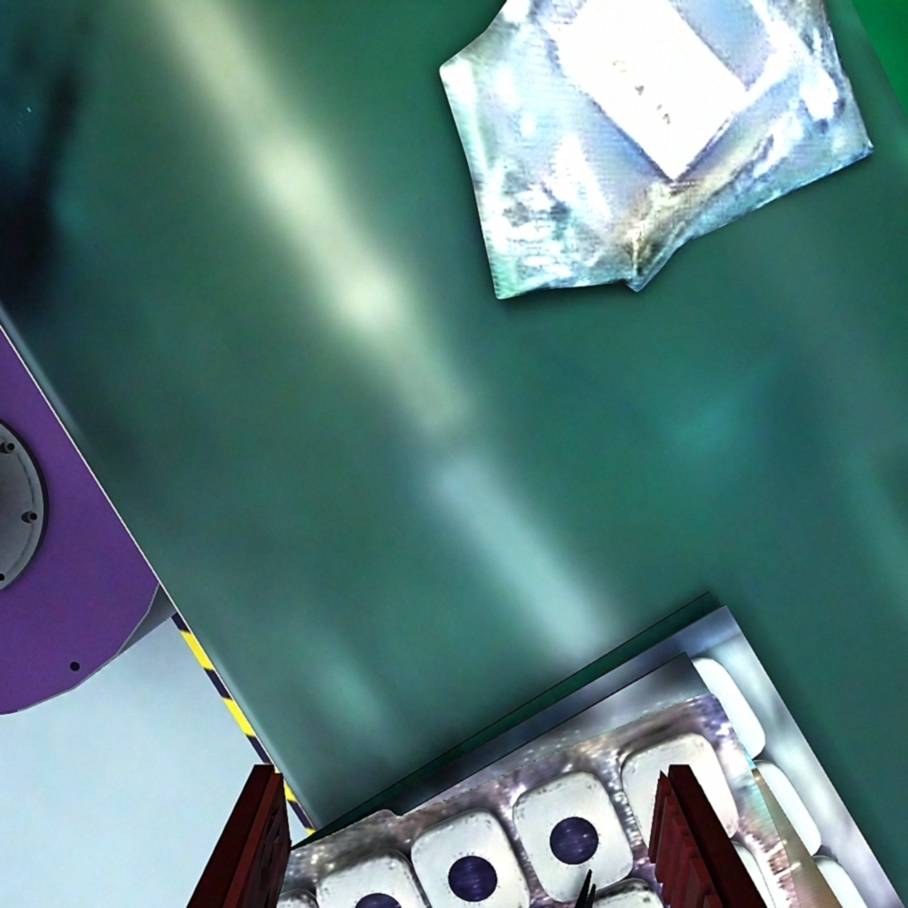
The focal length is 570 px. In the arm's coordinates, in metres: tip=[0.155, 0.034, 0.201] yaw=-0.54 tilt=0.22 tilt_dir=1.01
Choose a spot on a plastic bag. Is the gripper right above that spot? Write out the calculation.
Plastic bag: pixel (746, 128)
Spot straight below the gripper: (461, 601)
Gap right in the image ≈ 0.107 m
Gap up in the image ≈ 0.187 m
Image right, in the arm's axes = (cos(yaw), sin(yaw)) = (cos(-0.54), sin(-0.54)) = (0.858, -0.514)
Image up, in the arm's axes = (-sin(yaw), cos(yaw)) = (0.514, 0.858)
Move = gap right × image right + gap up × image up = 0.107 × (0.858, -0.514) + 0.187 × (0.514, 0.858) = (0.188, 0.105) m
Target = tip + move = (0.155, 0.034) + (0.188, 0.105) = (0.343, 0.139) m
Length of the move = √(0.188² + 0.105²) = 0.215 m
Lined up (within 0.02 m)? 0.215 ≥ 0.02, so no
